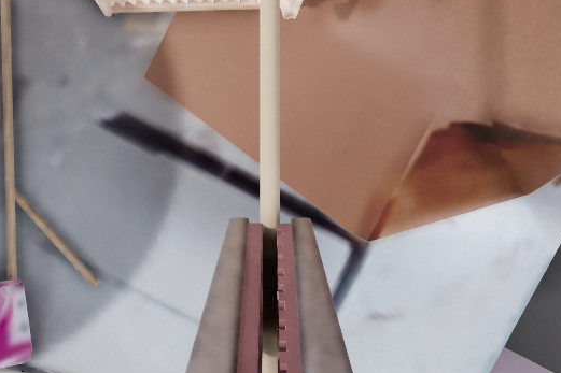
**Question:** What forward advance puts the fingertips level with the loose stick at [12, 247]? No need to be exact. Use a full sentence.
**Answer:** Counting only the direction the gripper points, the loose stick at [12, 247] is ahead of the jaw tips by 0.11 metres.

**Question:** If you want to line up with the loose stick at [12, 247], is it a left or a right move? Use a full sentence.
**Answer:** The side of the gripper that the loose stick at [12, 247] is on is the left.

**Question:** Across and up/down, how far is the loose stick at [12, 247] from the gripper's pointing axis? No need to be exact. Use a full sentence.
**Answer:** The in-plane displacement from the gripper axis to the loose stick at [12, 247] amounts to 0.14 metres to the left and 0.08 metres down.

